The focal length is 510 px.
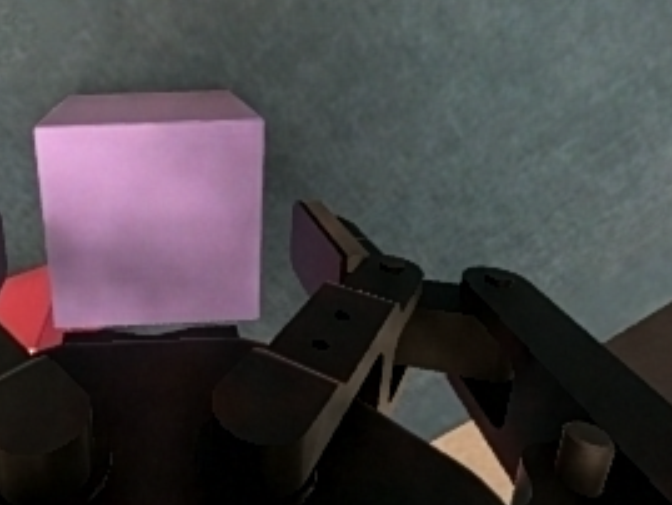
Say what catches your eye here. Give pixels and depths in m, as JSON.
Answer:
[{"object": "purple cube", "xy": [193, 246], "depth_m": 0.159}]

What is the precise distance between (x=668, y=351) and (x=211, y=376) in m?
0.432

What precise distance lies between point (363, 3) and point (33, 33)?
13.7 centimetres

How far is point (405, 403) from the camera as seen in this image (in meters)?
0.315

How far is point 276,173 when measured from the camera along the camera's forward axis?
231 millimetres

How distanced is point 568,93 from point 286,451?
0.793 ft

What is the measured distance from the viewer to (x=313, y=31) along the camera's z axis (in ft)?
0.680

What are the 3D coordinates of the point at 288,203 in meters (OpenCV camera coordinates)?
(-0.026, -0.025, 0.239)

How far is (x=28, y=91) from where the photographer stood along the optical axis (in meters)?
0.174

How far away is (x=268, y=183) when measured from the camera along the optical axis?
232 millimetres

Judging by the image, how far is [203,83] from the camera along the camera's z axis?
0.200 m

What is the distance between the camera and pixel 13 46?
164mm

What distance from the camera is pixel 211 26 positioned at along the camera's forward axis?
0.191 metres

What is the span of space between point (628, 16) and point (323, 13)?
128mm

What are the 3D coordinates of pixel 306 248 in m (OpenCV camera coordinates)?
(-0.011, -0.003, 0.145)
